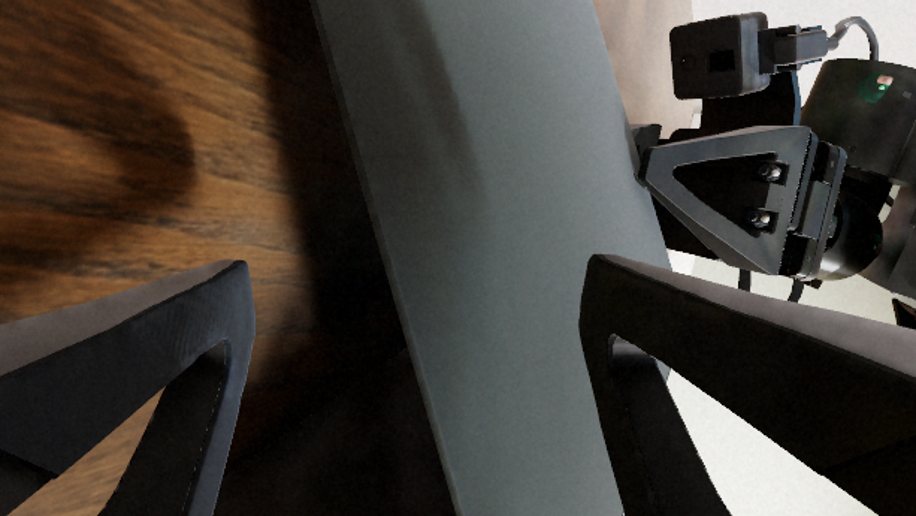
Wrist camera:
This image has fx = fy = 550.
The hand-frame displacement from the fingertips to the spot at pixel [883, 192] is 11.2 inches to the right, 3.1 inches down and 8.6 inches forward.
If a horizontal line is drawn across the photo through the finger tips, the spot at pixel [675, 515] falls below it.
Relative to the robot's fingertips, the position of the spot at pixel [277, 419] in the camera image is lower.
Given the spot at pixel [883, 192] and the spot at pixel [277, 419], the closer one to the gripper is the spot at pixel [277, 419].
